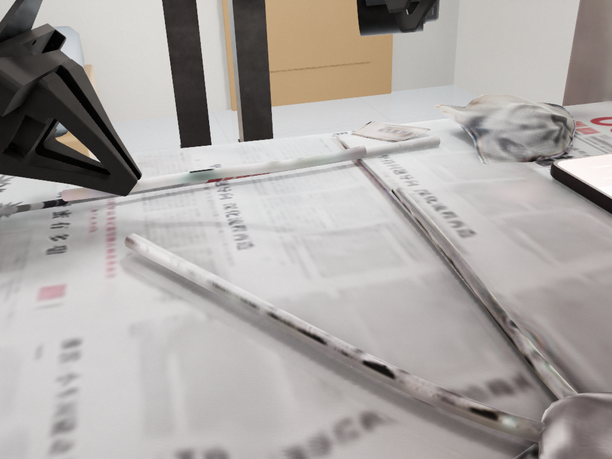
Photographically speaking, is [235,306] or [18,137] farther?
[18,137]

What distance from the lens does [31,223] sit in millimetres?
402

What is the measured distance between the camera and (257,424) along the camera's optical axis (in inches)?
9.46

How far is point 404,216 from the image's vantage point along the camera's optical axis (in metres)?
0.397

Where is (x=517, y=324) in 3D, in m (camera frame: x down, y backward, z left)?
(0.043, -0.284, -0.096)

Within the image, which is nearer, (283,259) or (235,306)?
(235,306)

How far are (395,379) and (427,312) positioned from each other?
0.068 meters

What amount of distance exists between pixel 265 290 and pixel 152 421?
0.323 ft

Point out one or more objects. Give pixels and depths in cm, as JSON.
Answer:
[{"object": "white paper tube", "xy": [164, 183], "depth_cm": 38.5}, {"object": "crumpled grey sheet", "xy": [548, 131], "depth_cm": 47.1}, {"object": "unfinished woven star", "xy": [559, 438], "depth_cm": 20.8}, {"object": "small printed paper", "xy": [370, 129], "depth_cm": 53.7}]

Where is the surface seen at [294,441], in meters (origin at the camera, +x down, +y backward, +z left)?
(0.078, -0.231, 0.004)

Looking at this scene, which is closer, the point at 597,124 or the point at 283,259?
the point at 283,259

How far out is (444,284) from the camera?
0.326 m

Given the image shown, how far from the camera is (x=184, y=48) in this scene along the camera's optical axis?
0.875 meters

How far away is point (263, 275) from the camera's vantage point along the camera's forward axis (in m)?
0.336

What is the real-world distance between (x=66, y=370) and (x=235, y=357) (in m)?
0.074

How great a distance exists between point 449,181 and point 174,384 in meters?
0.244

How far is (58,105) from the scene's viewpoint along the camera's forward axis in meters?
0.346

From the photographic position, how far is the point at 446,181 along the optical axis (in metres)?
0.426
